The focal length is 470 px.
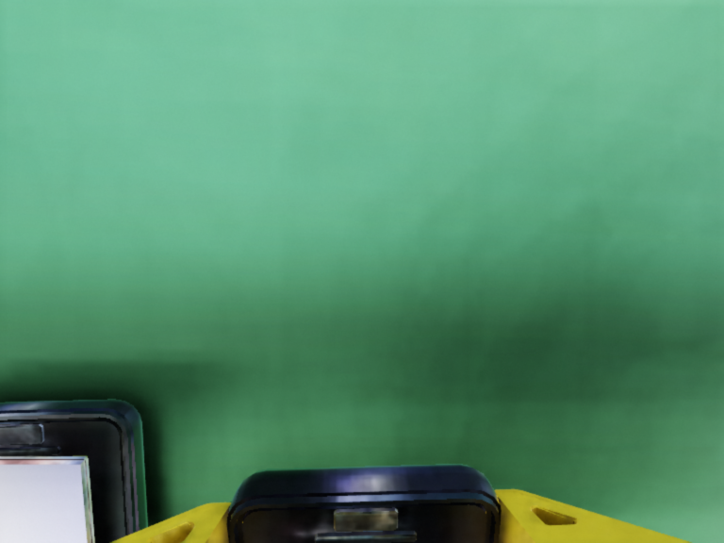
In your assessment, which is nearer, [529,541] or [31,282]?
[529,541]

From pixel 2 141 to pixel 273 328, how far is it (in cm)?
7.0

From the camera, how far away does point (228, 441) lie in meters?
0.112

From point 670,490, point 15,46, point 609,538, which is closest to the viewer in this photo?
point 609,538

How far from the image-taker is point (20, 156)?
10.1 centimetres

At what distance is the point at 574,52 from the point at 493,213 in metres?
0.041

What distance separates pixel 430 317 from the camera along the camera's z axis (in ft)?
0.368

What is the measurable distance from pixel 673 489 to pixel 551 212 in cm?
8.0

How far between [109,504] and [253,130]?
0.285ft

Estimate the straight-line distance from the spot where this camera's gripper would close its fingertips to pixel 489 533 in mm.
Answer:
22

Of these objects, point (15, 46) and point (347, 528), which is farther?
point (15, 46)

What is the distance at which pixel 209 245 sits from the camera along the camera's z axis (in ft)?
0.349

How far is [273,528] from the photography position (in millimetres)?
78

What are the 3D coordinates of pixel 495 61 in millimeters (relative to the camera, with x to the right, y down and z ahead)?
(30, -47, 106)

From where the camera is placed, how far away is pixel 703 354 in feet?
0.390

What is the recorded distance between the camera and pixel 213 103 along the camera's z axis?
103mm

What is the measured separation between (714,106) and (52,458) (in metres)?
0.164

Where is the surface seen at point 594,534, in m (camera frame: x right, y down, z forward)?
(0.033, 0.038, 0.067)

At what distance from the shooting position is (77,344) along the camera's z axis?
10.7 centimetres

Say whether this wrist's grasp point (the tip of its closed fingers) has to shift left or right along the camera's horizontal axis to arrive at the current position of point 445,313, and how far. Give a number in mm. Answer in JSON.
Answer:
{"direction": "right", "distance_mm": 20}

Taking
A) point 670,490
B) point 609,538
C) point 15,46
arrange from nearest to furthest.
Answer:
point 609,538
point 15,46
point 670,490

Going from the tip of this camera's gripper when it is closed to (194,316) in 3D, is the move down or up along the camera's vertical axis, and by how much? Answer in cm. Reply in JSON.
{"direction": "up", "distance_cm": 3.6}

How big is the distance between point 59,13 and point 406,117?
7.6cm

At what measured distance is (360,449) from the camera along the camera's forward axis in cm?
11.5

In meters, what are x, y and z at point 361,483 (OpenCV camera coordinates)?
(0.000, 0.035, 0.079)

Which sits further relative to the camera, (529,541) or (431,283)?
(431,283)

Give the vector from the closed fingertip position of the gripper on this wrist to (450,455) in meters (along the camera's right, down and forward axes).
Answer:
(0.022, 0.000, 0.030)
